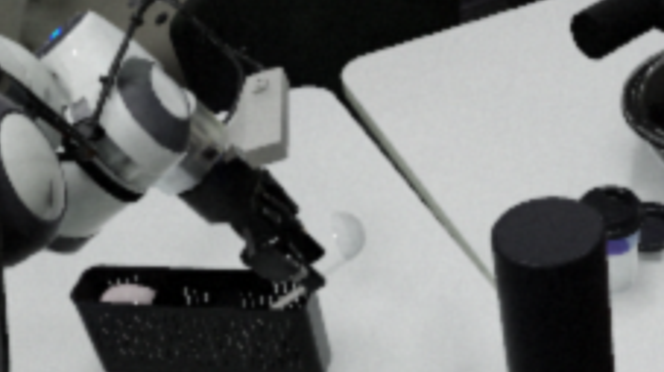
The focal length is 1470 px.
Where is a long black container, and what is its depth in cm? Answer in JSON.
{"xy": [209, 352], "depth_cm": 157.2}
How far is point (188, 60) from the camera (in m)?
2.180
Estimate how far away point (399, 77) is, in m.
2.045
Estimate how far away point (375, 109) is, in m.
1.987
